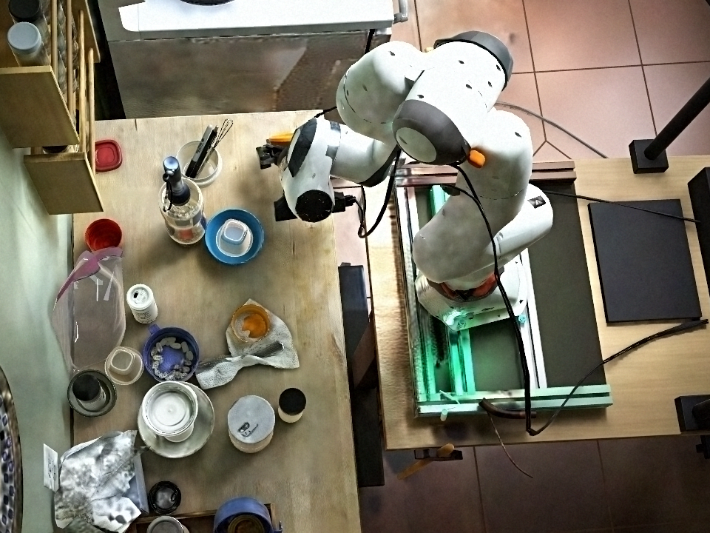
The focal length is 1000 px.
What depth would a depth sensor at the camera report for the little tub @ (126, 369)? Answer: 184 cm
how far the little tub @ (126, 369) from the clear bag @ (82, 300) Answer: 16 cm
Camera distance of the blue measuring cup @ (155, 334)? Answer: 189 cm
What's the depth to the surface at (219, 1)? Answer: 217 cm
